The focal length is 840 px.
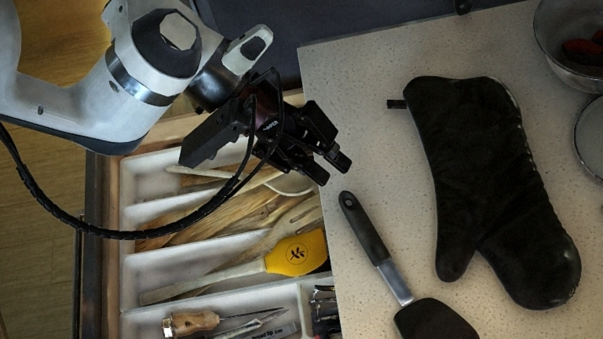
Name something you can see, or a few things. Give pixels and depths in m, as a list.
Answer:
- black oven mitts (476, 115): 1.173 m
- yellow spatula (307, 256): 1.257 m
- black turner (443, 322): 1.032 m
- wooden handled ice pick (177, 326): 1.260 m

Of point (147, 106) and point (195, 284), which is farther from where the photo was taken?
point (195, 284)

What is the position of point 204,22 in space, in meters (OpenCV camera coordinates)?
(-0.149, -0.226, 1.289)

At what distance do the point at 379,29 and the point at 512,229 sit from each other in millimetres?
428

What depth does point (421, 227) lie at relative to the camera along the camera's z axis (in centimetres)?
114.3

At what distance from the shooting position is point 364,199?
118.0 centimetres

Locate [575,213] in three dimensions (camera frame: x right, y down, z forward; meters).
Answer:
(0.365, 0.058, 1.117)

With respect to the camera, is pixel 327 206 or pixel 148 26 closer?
pixel 148 26

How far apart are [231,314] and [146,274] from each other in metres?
0.164

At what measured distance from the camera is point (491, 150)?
3.737 ft

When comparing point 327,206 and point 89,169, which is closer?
point 327,206

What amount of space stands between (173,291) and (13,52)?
0.601 metres

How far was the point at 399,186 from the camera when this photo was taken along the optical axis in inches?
46.55

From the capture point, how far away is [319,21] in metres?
1.317

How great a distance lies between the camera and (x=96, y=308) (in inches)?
48.19

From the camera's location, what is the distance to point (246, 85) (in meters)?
1.066

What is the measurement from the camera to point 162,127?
1416 mm

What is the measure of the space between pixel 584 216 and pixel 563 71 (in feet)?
0.682
